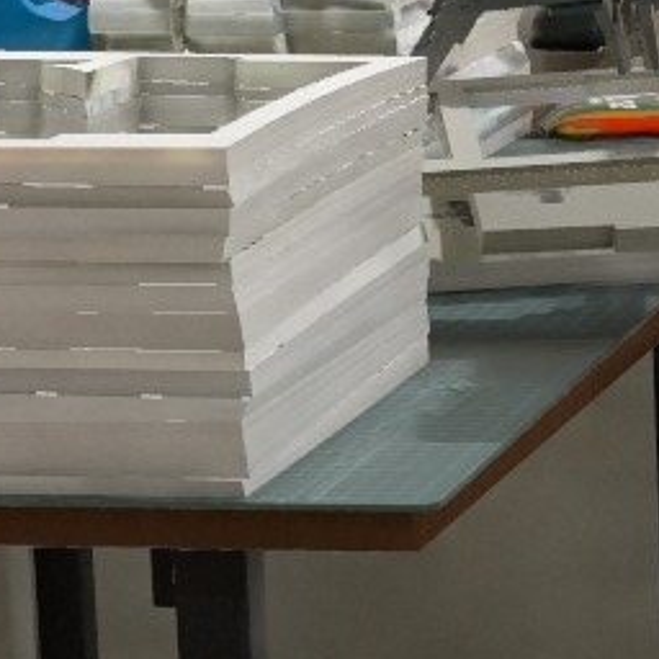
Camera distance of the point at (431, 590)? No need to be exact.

11 ft

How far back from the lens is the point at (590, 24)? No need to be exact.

10 ft

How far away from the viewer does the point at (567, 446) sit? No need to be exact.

11 ft

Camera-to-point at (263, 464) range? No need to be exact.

7 ft

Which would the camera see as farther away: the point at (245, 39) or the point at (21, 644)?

the point at (21, 644)

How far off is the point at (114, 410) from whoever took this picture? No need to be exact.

7 ft

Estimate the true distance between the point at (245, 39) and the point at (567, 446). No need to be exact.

2 ft

